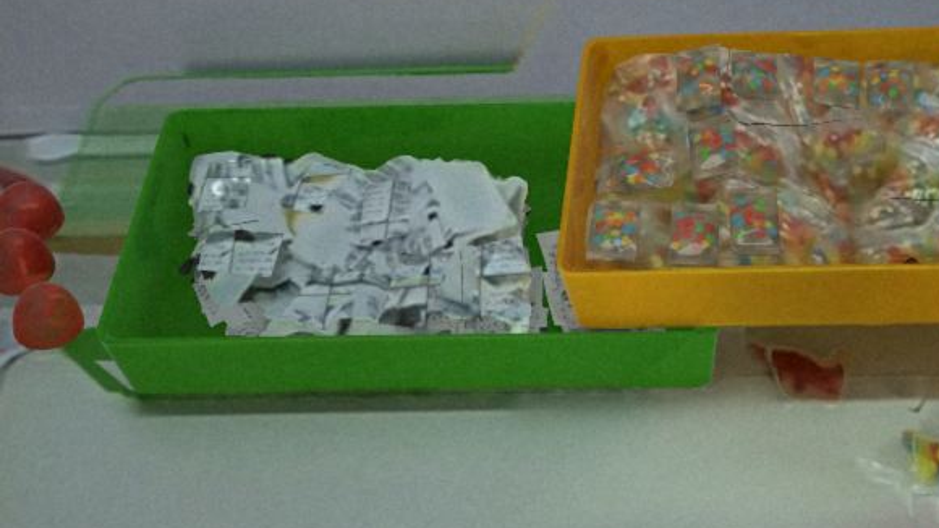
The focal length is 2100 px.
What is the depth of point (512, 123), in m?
0.924
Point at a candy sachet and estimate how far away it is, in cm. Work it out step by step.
Location: (604, 238)
Opposite edges: (591, 228), (637, 233)
Apparent size = √((637 − 591)² + (233 − 228)²) = 46 px
Real size ≈ 1.8 cm
Depth = focal length × real size ÷ apparent size = 2100 × 1.8 ÷ 46 = 82.2 cm
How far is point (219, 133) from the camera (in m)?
0.938
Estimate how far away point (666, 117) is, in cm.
86.9
